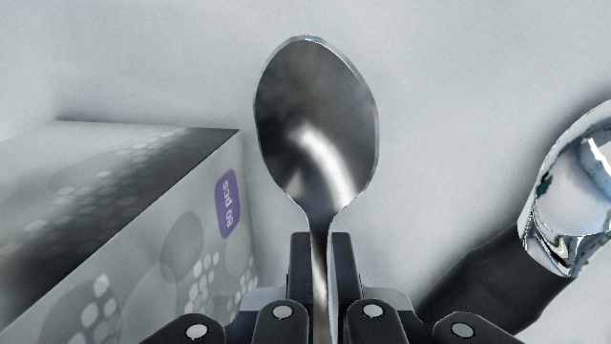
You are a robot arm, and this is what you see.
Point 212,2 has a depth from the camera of 17.8 cm.
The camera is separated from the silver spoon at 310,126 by 12.8 cm.
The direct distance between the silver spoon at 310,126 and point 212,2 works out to 8.4 cm.
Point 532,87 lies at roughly 15.8 cm from the camera.
